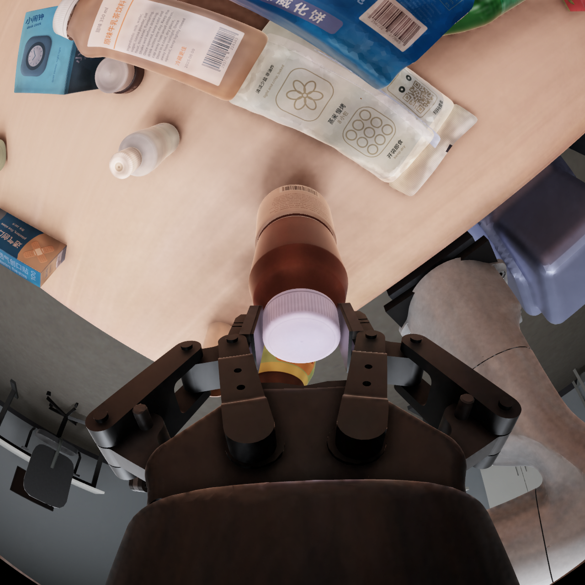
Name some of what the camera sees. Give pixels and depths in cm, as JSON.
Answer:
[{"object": "small white bottle", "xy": [154, 151], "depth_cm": 19.3}, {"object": "blue narrow box", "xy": [29, 261], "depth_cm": 25.9}]

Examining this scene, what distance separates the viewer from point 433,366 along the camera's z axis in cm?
9.1

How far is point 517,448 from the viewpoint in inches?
6.70

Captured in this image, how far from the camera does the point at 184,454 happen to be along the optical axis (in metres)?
0.061

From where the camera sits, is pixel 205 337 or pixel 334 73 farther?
pixel 205 337

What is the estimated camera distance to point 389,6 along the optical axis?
0.110 metres

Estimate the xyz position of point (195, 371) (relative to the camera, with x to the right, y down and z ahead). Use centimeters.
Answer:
(-3.9, 3.2, 10.9)

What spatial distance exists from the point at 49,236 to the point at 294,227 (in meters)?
0.366

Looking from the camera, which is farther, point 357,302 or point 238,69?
point 357,302

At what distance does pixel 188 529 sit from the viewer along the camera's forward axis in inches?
0.96

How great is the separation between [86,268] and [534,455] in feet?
1.832

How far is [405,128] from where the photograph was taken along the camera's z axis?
0.687 ft

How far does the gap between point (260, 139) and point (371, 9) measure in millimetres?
160

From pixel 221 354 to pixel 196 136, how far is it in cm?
23.2

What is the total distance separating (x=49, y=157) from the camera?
0.234 metres

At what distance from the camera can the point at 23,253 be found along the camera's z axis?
25.8 cm

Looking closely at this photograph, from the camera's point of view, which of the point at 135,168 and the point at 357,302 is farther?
the point at 357,302

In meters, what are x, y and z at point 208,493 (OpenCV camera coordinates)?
(-0.011, 0.026, 0.030)
